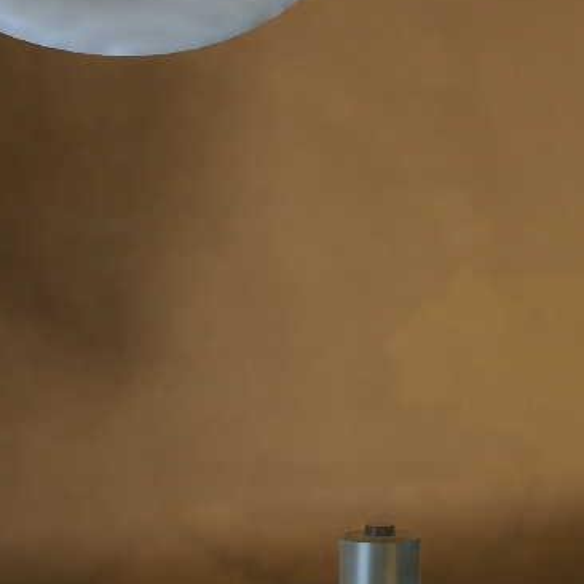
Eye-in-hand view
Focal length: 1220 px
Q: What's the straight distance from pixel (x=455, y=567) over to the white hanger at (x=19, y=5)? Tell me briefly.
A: ~20.5 cm
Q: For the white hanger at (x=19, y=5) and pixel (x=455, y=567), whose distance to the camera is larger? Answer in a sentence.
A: Pixel (x=455, y=567), it's more distant.
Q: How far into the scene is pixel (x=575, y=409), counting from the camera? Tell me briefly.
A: Somewhere near 27.2 cm.
